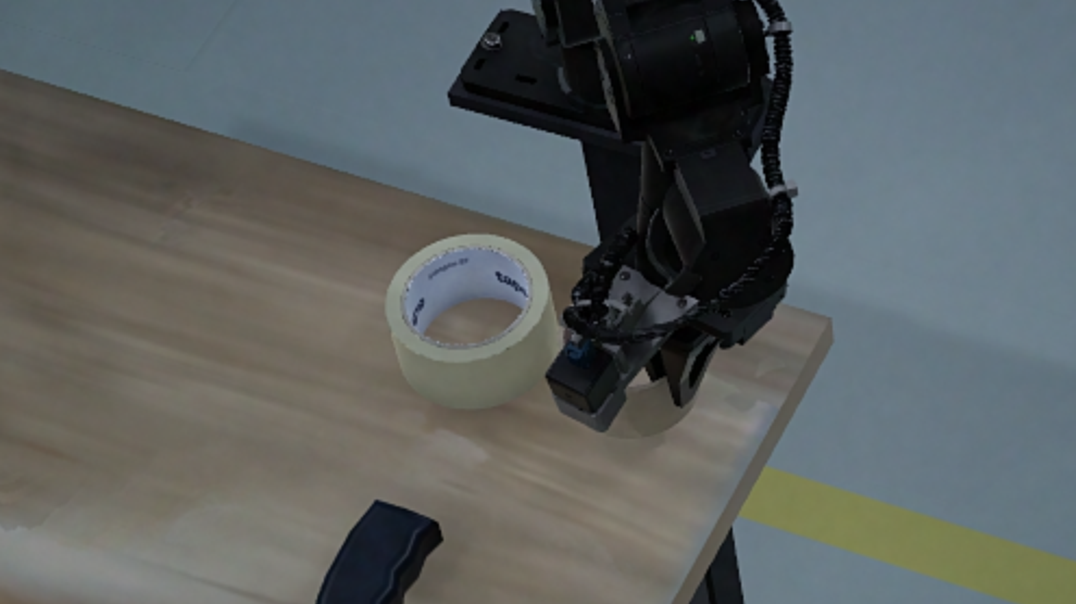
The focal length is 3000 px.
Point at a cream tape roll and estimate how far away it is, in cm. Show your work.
Pixel: (524, 359)
Opposite edges: (449, 237), (497, 405)
Apparent span = √((497 − 449)² + (405 − 237)²) = 175 px
True span ≈ 11.2 cm
Depth = focal length × true span ÷ apparent span = 3000 × 11.2 ÷ 175 = 192.0 cm
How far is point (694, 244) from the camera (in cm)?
156.9
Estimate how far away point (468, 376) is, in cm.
180.9
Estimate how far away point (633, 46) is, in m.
1.564
